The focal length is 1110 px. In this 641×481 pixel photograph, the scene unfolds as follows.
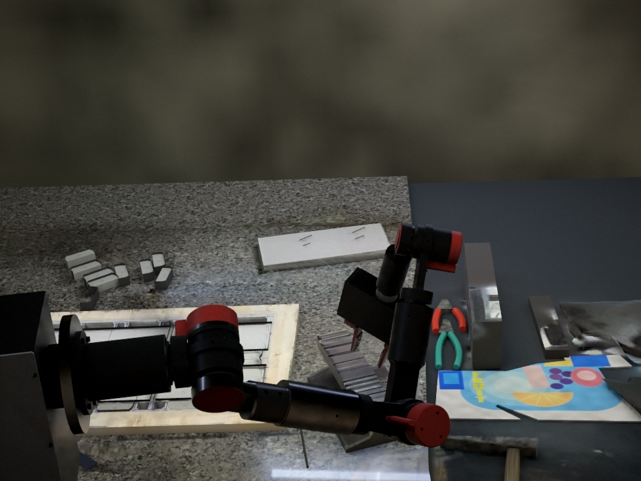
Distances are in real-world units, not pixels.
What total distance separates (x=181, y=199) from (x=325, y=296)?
64.1 cm

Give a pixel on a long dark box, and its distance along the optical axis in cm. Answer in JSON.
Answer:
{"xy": [484, 296], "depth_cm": 219.9}

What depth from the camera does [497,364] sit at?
2.159m

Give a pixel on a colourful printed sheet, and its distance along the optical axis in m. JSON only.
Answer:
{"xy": [474, 399], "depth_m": 2.080}

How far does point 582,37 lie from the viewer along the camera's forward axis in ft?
11.084

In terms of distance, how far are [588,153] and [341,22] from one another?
0.894 m

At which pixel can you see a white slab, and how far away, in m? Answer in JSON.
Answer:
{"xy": [364, 247], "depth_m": 2.551}

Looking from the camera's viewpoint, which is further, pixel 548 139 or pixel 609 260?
pixel 548 139

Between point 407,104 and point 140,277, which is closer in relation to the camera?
point 140,277

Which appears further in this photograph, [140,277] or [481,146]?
[481,146]

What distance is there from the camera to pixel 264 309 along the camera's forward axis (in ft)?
7.680

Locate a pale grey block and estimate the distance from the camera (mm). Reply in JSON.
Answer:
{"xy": [106, 282], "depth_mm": 2483}

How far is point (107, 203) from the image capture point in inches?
113.47

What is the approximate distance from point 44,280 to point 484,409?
1077 mm

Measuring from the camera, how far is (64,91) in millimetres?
3566

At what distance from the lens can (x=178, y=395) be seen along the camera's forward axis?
6.848ft

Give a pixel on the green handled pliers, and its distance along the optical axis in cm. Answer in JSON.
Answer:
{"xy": [446, 328], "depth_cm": 228.3}

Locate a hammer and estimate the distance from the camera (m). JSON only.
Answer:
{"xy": [471, 444], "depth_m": 1.942}

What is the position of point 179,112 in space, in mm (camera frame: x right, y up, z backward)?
(-451, 411, -3576)

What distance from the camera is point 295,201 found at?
9.276 ft

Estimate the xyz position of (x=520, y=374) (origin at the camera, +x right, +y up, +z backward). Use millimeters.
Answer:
(384, -258, -2141)

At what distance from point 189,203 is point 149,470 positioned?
104.5cm

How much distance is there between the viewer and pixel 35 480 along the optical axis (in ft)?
5.027
